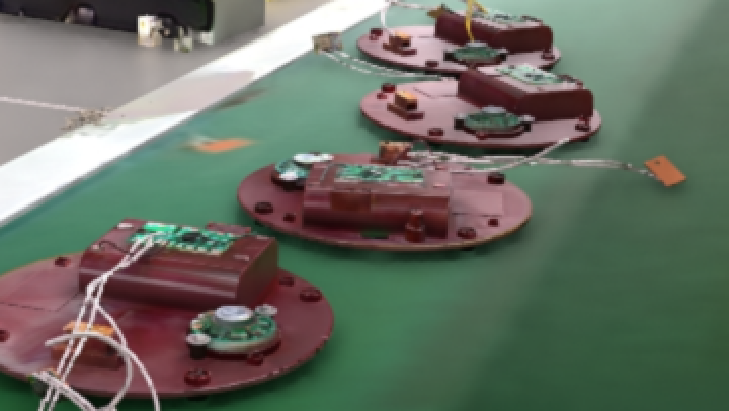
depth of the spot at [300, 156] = 65.1cm.
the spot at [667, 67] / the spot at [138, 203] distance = 41.9cm.
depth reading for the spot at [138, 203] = 63.3cm.
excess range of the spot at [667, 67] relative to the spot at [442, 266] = 34.9cm.
